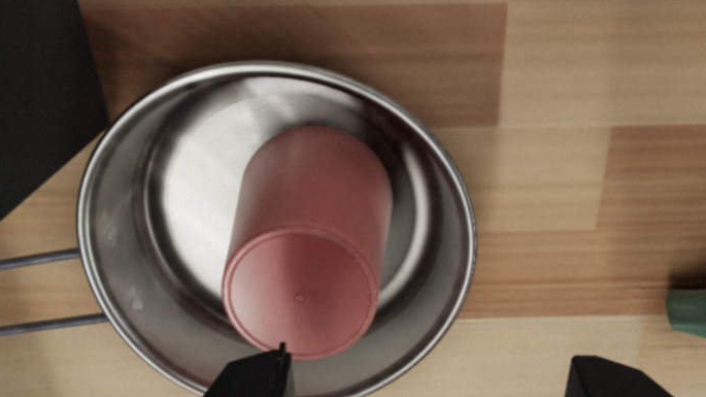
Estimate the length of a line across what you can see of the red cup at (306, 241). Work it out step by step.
Actual span: about 3.3 cm
Opposite edges: (232, 227), (384, 257)
Span in pixels = sqrt((384 - 232)^2 + (257 - 227)^2) = 155 px
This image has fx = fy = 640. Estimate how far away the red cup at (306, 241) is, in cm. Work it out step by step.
Distance = focal length * actual span / span in pixels = 640 * 3.3 / 155 = 13.6 cm
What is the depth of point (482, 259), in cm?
19.1
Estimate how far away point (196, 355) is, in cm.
18.0
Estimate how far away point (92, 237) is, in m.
0.15
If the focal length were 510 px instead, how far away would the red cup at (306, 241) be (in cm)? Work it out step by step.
Distance = focal length * actual span / span in pixels = 510 * 3.3 / 155 = 10.9 cm
